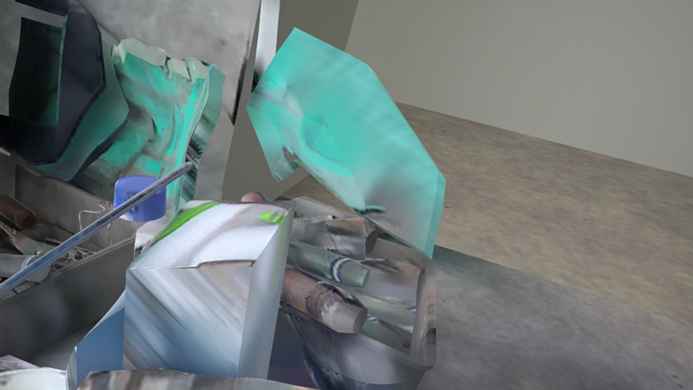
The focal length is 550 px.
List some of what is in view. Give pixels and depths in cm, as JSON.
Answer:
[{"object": "turquoise panel", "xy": [365, 147], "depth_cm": 66.0}, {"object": "grey-brown cylinder", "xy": [333, 313], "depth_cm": 49.7}]

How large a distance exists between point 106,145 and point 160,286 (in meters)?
0.47

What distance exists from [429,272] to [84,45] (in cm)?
52.1

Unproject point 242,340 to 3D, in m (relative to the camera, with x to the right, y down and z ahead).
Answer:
(-0.065, 0.092, 0.348)

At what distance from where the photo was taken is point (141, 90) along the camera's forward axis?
2.371 feet

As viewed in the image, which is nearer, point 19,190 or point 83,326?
point 83,326

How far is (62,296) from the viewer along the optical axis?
0.56 metres

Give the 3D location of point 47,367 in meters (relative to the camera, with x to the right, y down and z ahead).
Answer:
(-0.260, 0.150, 0.481)

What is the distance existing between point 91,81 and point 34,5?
0.13 metres

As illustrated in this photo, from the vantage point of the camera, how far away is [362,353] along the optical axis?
1.668 feet

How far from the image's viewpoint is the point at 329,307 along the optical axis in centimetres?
50.0

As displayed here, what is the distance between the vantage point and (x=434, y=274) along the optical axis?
2.085 ft

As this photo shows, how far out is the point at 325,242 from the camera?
1.856ft

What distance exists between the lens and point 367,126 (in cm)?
65.4

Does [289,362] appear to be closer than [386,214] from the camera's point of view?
Yes

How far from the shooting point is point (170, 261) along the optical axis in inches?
13.31

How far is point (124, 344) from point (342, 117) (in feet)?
1.29

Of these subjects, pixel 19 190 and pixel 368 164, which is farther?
pixel 19 190
